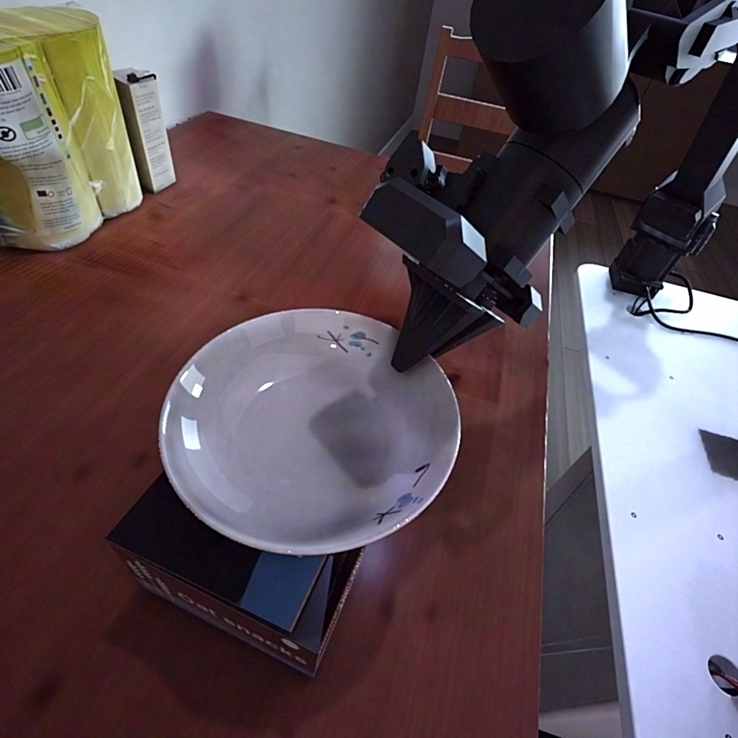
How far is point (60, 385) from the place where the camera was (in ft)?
1.36

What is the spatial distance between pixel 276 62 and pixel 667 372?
49.47 inches

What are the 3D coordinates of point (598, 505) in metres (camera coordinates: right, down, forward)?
(0.224, 0.134, 0.411)

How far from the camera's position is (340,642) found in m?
0.30

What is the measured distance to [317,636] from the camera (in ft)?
0.75

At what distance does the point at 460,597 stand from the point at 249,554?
0.18m

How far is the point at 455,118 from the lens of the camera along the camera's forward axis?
1.22 m

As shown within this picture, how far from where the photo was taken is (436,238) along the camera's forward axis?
193 mm

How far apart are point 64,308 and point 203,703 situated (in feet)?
1.42

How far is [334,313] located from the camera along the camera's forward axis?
12.37 inches

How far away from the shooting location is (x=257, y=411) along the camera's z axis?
28.6 centimetres

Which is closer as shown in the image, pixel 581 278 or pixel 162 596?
pixel 162 596

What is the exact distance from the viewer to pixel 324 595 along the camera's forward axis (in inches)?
9.52

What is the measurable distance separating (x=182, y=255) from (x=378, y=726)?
561mm

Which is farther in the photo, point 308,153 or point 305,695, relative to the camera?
point 308,153

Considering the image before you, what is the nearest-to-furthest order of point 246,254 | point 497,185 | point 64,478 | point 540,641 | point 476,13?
point 476,13, point 497,185, point 540,641, point 64,478, point 246,254

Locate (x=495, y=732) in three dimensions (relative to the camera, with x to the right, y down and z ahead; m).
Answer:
(0.083, 0.240, 0.277)
